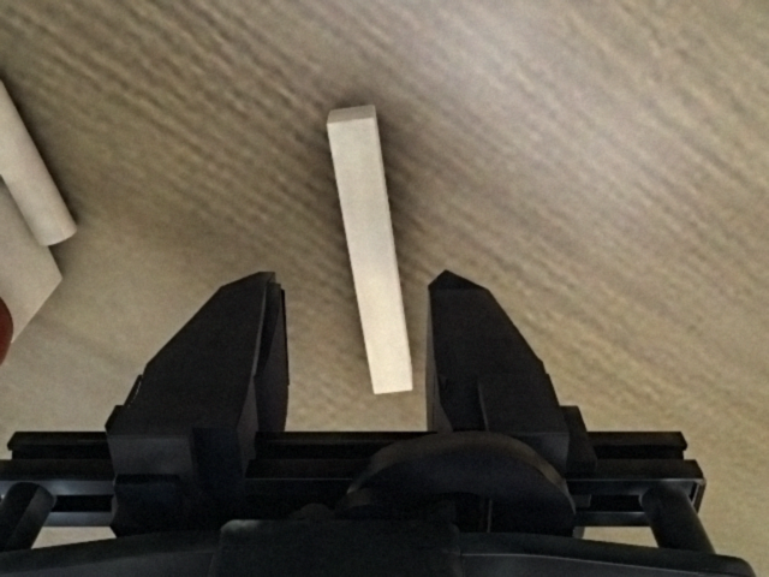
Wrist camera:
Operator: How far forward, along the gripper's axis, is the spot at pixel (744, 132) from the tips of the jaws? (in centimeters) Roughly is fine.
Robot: Around 3 centimeters to go.
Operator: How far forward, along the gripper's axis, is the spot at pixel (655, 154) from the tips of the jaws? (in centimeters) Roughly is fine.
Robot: Around 3 centimeters to go.
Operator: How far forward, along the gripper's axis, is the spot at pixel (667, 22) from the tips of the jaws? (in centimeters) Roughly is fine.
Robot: Around 3 centimeters to go.
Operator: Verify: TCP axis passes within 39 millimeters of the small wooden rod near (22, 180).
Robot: No
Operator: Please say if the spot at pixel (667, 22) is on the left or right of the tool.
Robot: Easy: right.
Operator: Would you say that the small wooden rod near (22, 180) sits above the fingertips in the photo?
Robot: Yes.
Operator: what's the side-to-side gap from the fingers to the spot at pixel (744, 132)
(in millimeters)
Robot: 84 millimeters right, more or less.
